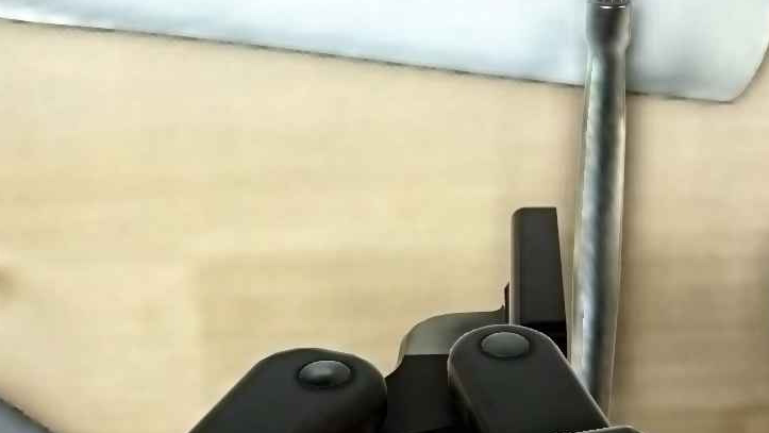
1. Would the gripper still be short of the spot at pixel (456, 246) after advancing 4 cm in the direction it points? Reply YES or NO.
NO
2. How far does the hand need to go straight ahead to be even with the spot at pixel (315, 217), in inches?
1 in
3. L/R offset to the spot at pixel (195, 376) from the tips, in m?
left: 0.08 m
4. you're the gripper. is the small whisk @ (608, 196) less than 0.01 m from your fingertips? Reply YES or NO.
NO
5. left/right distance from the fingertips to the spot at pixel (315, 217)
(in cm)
left: 5 cm
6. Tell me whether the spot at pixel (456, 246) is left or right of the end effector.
left
